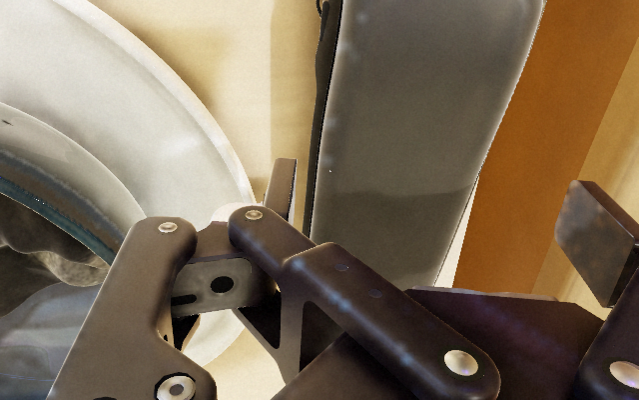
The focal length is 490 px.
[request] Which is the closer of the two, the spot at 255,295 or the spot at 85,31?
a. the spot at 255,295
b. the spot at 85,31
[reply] a. the spot at 255,295
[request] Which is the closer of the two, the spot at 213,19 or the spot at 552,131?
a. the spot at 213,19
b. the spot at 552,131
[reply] a. the spot at 213,19
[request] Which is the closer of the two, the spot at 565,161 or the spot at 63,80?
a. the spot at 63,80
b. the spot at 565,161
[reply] a. the spot at 63,80
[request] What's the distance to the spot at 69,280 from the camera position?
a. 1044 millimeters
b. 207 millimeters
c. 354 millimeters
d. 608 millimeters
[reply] b. 207 millimeters
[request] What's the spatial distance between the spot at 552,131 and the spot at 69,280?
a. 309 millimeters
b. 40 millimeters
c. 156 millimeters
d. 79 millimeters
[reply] a. 309 millimeters
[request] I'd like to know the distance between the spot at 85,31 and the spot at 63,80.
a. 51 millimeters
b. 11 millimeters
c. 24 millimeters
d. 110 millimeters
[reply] c. 24 millimeters
